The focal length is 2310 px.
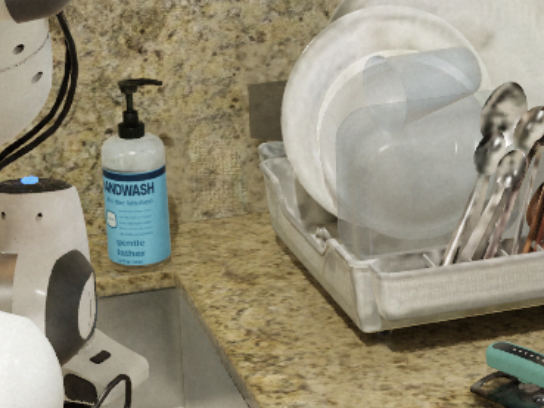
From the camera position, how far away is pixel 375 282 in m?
2.016

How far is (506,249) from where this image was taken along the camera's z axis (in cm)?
206.8

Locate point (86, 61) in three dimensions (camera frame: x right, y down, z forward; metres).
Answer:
(-0.187, -0.144, 2.322)

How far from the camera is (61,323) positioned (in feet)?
5.871

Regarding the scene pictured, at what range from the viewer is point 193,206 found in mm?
2404

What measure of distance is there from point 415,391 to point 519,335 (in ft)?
0.496

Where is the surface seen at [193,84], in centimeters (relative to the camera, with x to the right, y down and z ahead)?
(-8.0, -12.2, 236.0)

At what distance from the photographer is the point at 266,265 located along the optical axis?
7.496 ft

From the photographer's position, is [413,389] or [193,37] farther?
[193,37]

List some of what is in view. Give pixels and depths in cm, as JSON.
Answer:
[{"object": "white plate", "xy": [336, 86], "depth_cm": 221.7}, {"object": "spoon", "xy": [488, 146], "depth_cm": 202.7}, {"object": "blue soap bottle", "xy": [133, 171], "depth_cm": 225.1}]

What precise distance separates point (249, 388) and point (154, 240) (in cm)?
30.8

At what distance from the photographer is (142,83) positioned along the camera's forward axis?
2.251 m

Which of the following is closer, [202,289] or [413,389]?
[413,389]

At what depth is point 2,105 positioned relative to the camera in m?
1.651

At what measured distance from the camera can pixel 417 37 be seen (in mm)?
2248

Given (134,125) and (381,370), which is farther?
(134,125)

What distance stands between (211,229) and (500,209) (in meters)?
0.438

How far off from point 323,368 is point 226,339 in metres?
0.115
